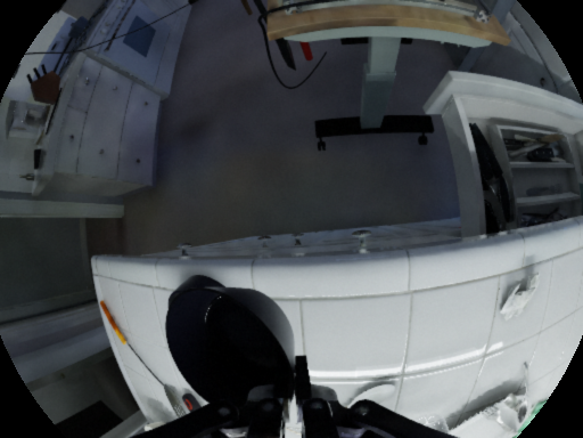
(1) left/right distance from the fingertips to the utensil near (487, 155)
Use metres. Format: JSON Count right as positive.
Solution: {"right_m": 0.350}
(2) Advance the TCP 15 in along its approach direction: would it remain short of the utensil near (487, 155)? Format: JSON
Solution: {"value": false}
